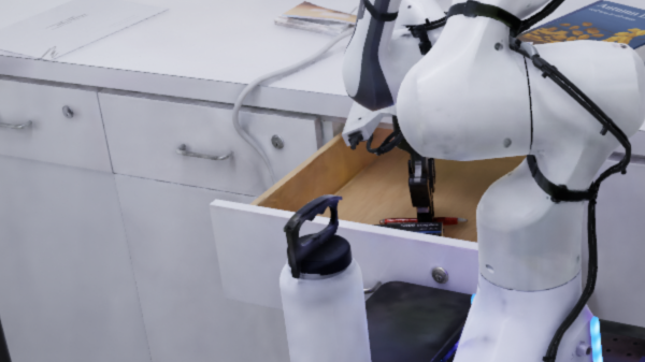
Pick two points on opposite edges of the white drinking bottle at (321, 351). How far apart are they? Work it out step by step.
Actual size ≈ 8.7 cm
Opposite edges: (290, 355), (369, 346)
Size in the image = √((369 − 290)² + (355 − 346)²) = 80 px
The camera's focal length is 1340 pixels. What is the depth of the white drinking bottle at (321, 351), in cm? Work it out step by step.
Distance from the camera = focal length × actual size / size in the image = 1340 × 8.7 / 80 = 145.7 cm
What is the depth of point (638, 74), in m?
1.311
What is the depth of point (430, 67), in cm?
132.1
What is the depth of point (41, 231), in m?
2.607
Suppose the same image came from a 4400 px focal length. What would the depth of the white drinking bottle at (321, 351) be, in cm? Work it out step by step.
Distance from the camera = focal length × actual size / size in the image = 4400 × 8.7 / 80 = 478.5 cm
